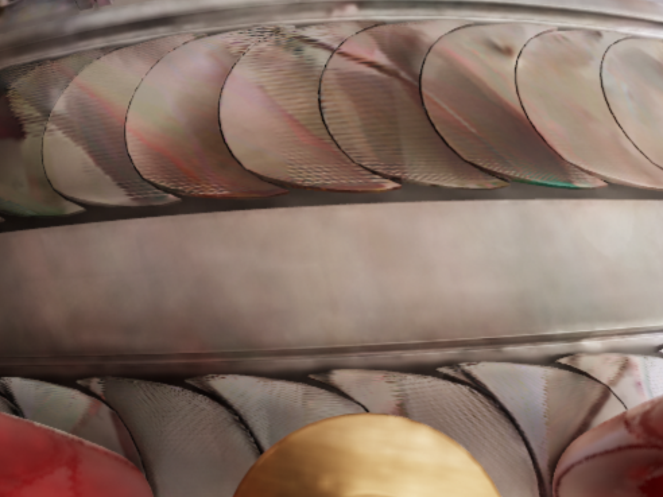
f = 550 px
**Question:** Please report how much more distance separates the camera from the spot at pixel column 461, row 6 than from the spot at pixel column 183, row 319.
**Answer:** roughly 116 mm

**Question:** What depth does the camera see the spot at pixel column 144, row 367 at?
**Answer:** roughly 336 mm

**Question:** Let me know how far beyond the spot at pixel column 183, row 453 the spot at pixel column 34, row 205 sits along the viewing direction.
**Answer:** roughly 80 mm

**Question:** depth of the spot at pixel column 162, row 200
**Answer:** roughly 376 mm

